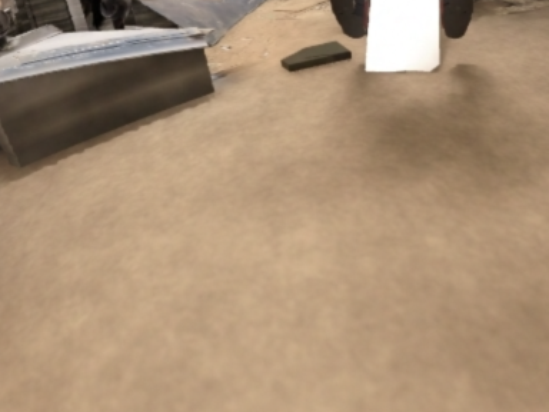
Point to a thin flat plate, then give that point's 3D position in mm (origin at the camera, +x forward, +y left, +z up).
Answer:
(403, 6), at (588, -178, 282)

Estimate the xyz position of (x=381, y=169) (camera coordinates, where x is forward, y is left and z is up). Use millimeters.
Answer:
(412, -97, 33)

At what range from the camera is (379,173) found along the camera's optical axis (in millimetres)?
408

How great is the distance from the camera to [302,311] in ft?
1.02

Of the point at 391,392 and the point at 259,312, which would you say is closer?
the point at 391,392

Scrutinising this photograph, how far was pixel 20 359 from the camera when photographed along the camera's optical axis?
314mm

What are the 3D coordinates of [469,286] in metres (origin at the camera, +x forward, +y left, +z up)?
(0.293, -0.132, -0.058)

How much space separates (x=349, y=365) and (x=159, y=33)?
53.1cm

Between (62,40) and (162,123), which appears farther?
(62,40)

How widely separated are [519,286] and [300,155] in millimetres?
247

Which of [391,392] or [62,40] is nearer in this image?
[391,392]

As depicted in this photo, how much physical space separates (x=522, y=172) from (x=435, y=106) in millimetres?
145

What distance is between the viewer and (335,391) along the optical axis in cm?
25.9

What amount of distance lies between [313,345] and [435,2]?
1.697ft

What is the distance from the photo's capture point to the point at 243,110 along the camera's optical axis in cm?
54.9

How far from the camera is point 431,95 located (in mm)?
502

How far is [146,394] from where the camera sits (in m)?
0.28

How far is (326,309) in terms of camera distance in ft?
1.01
